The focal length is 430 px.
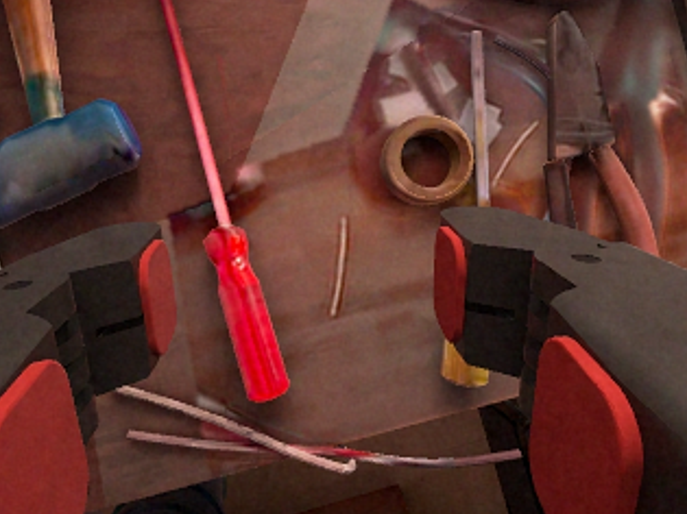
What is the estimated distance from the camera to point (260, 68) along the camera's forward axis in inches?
9.94

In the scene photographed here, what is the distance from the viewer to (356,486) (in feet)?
3.350

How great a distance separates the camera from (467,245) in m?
0.125

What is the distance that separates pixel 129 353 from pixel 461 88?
23.6 centimetres

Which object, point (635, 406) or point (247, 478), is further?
point (247, 478)

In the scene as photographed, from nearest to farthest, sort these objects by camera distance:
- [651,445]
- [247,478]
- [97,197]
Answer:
[651,445], [97,197], [247,478]

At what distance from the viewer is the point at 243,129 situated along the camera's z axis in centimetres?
25.3

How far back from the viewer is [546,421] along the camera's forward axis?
0.274 ft

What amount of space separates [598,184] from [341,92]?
0.165m

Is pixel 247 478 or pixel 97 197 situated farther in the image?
pixel 247 478

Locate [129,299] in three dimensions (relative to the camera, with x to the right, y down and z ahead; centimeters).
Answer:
(-6.2, 1.2, 11.6)

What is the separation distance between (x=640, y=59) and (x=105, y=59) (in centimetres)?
32.5

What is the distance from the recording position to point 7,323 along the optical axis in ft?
0.245

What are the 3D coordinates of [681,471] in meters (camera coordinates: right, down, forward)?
(0.037, 0.024, 0.055)

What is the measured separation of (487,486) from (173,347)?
1.012 metres

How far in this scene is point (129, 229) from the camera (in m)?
0.143

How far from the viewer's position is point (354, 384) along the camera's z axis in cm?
26.5
